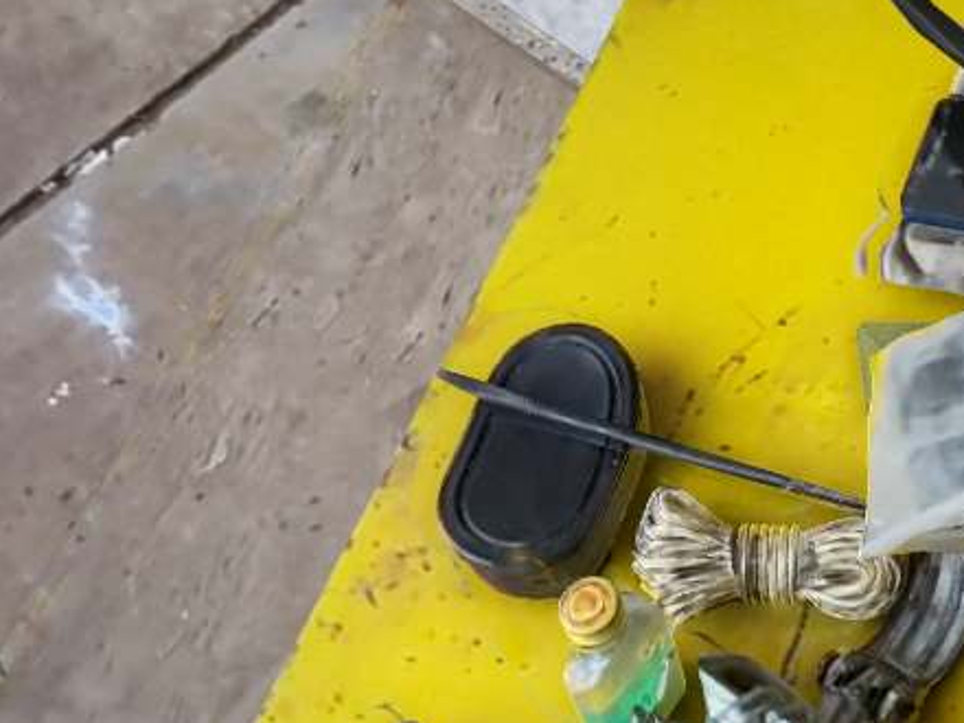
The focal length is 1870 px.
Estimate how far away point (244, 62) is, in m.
1.700
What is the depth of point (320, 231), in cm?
157.3
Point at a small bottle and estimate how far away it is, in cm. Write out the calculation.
Pixel: (651, 680)
Edges: (580, 718), (670, 629)
Span in pixels = sqrt((670 - 580)^2 + (718 - 629)^2) = 127 px
Actual span ≈ 4.7 cm
Depth = focal length * actual span / span in pixels = 1870 * 4.7 / 127 = 69.2 cm
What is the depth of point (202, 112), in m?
1.672
